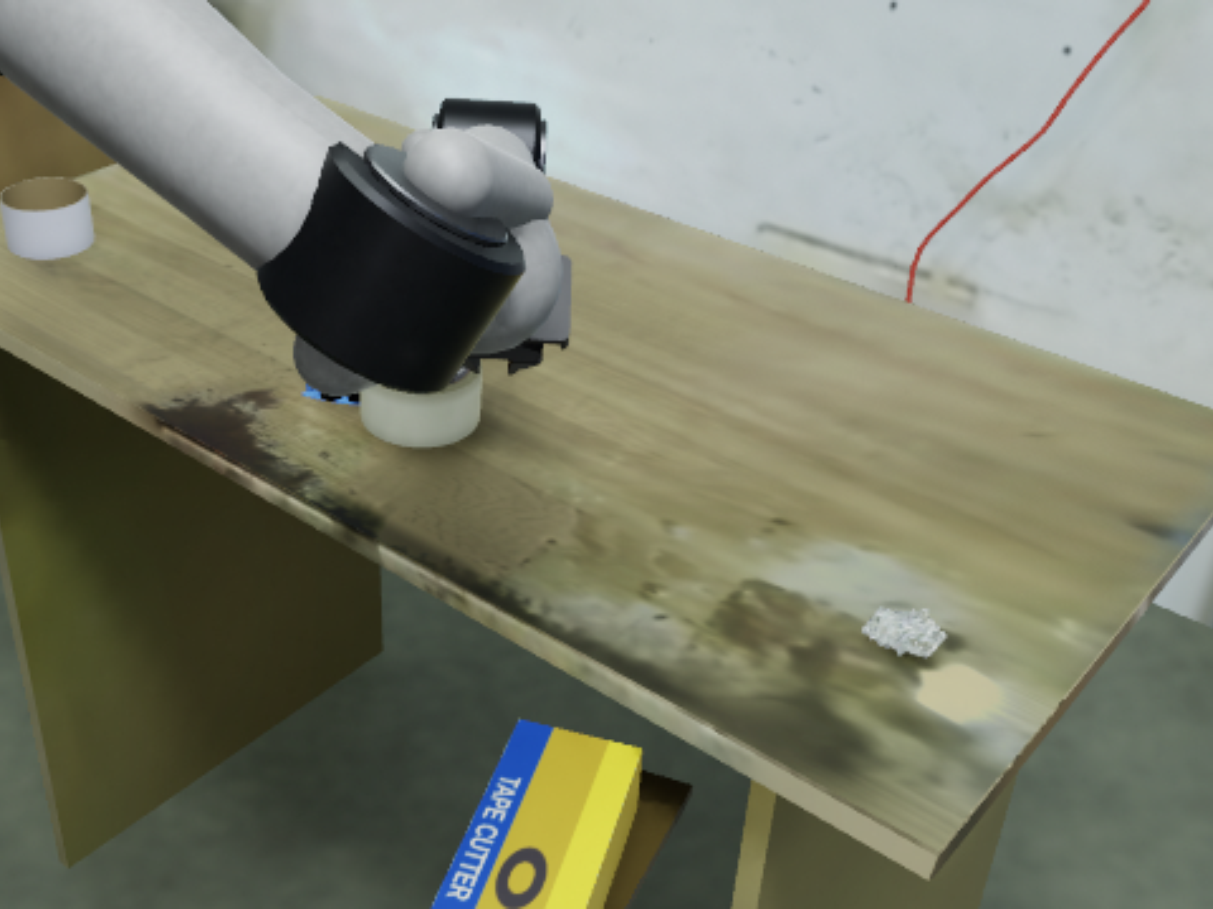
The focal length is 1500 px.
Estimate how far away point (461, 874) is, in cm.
87.2
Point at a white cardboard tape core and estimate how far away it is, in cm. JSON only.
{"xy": [49, 218], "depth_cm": 136.9}
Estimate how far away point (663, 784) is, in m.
1.014
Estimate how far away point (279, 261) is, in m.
0.557
